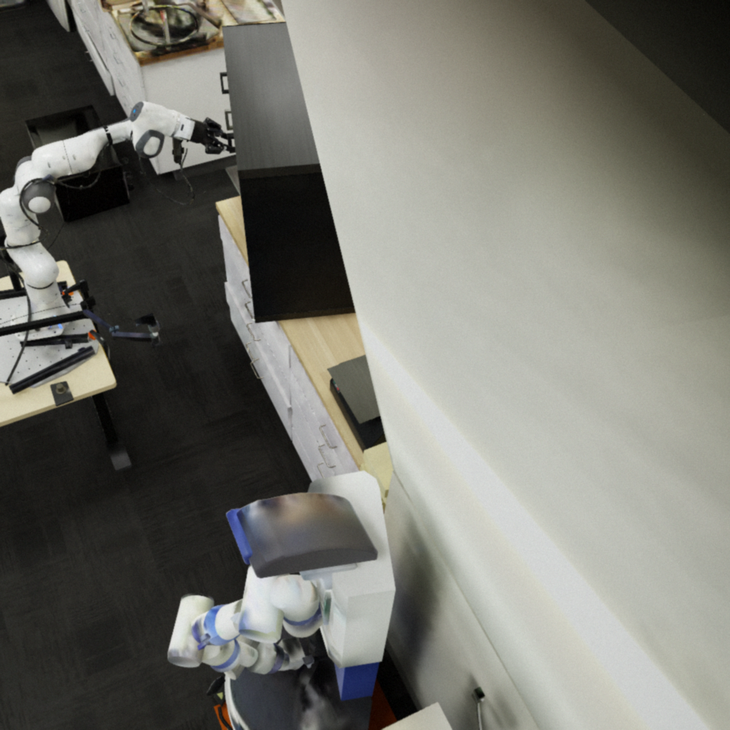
(1) Which is closer: point x=402, y=319, the counter drawer located at x=252, y=343?
Solution: Point x=402, y=319.
(2) camera to point x=274, y=52 distance pls
Answer in meters. Roughly is fine.
Solution: Approximately 3.0 metres.
(3) Point x=187, y=418 closer than 3 metres to the lens?
Solution: Nope.
(4) How much distance separates the camera from point x=217, y=589 (meters)? Roughly is fine.
Solution: Approximately 3.5 metres.
(5) Could you estimate how far point x=164, y=617 is from the camera (meters)? Roughly is fine.
Solution: Approximately 3.5 metres.
(6) Taking depth into account, what's the distance between point x=402, y=319 and the counter drawer located at x=252, y=343 (meters)? Roughly is fine.
Solution: Approximately 1.8 metres.
(7) Estimate the distance from the camera to point x=231, y=628. Answer in meters. Roughly is fine.
Solution: Approximately 2.4 metres.
